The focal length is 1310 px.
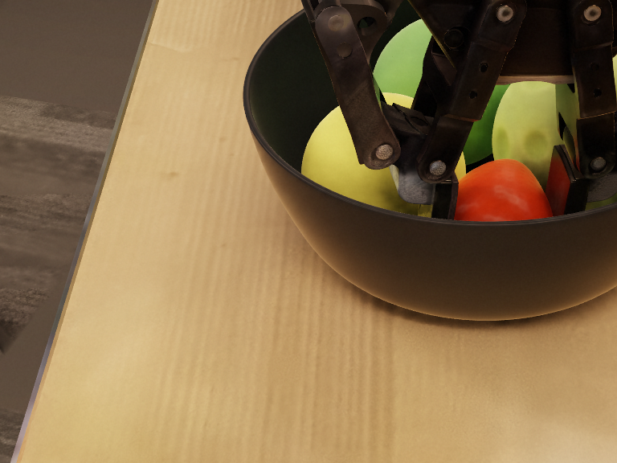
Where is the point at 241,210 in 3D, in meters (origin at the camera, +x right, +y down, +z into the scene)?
(-0.027, -0.008, 0.522)

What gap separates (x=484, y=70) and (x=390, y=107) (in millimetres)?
40

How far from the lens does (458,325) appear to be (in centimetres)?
46.2

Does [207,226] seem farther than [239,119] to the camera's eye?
No

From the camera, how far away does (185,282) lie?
0.49 meters

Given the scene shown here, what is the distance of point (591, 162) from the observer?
1.373ft

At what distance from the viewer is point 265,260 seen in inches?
19.57

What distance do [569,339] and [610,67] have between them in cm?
10.4

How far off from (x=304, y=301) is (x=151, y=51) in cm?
19.9

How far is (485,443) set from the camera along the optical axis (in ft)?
1.37

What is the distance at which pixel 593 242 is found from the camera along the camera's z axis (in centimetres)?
41.1

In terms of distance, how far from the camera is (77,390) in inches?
17.68

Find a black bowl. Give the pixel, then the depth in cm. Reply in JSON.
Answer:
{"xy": [279, 127], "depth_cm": 49.9}

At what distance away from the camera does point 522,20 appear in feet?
1.25

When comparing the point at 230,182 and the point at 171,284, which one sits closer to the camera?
the point at 171,284

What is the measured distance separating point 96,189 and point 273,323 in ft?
0.46

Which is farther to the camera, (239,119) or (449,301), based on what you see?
(239,119)

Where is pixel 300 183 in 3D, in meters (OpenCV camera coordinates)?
(-0.003, -0.016, 0.427)
